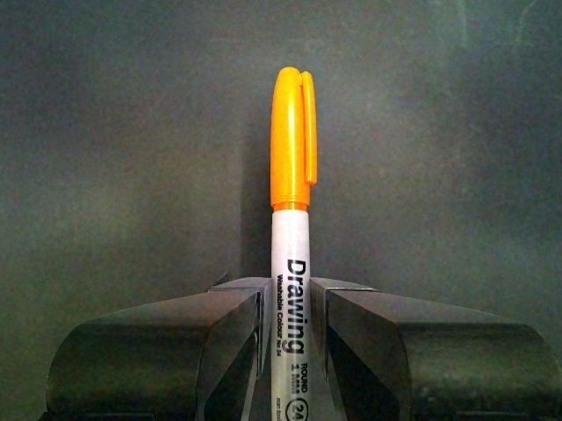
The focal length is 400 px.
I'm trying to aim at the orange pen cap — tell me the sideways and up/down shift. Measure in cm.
Right 0.1 cm, up 3.7 cm.
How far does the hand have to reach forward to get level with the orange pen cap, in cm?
0.7 cm.
